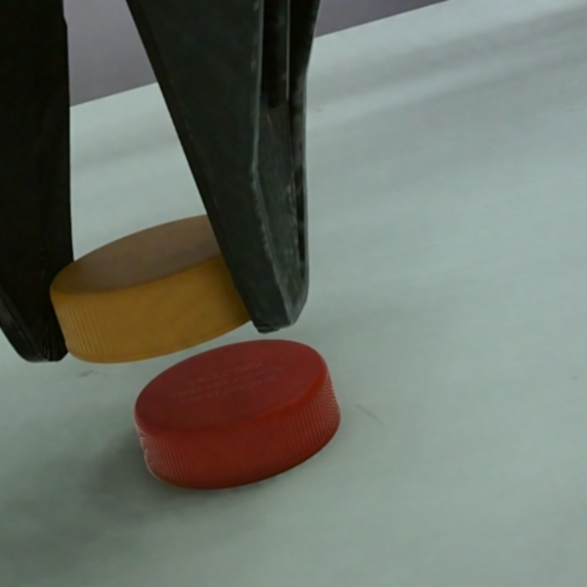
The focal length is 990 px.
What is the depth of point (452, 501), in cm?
15.9
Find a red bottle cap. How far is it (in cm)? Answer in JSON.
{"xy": [263, 412], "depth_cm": 17.9}
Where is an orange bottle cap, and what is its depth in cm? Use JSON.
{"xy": [108, 305], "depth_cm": 15.6}
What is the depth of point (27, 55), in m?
0.18
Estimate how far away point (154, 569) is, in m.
0.16
